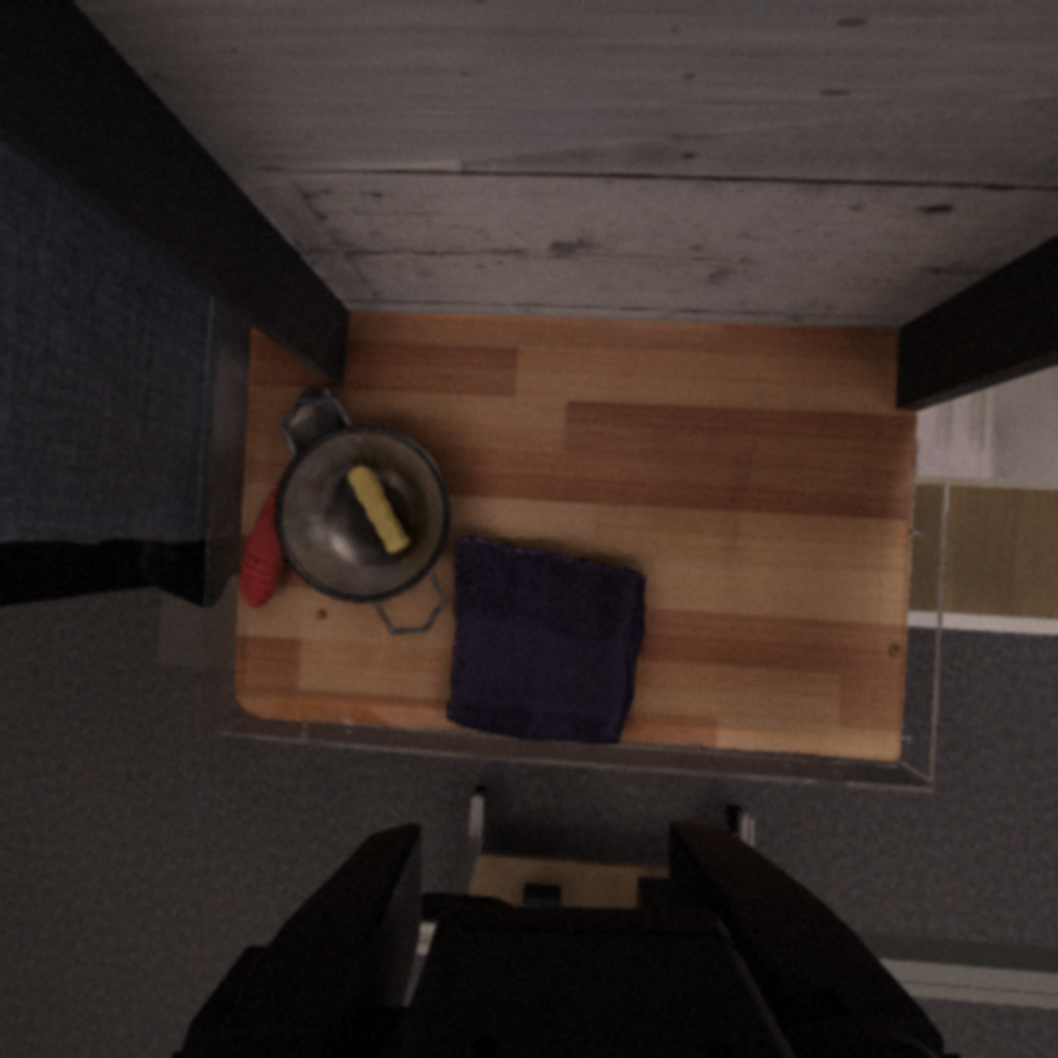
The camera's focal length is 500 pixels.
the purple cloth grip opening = 10.6 centimeters
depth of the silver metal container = 29.0 centimeters
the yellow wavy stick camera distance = 28.7 centimeters
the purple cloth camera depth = 28.3 centimeters
